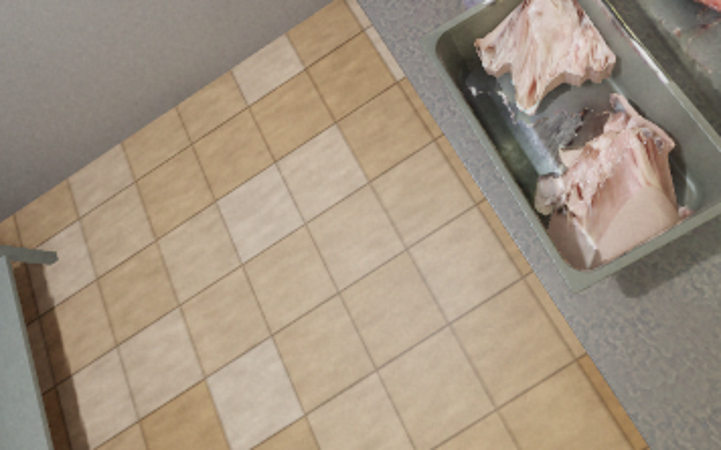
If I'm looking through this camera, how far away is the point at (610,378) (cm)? 96 centimeters
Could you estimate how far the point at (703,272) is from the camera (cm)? 92 centimeters
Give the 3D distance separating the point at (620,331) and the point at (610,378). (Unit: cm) 8 centimeters
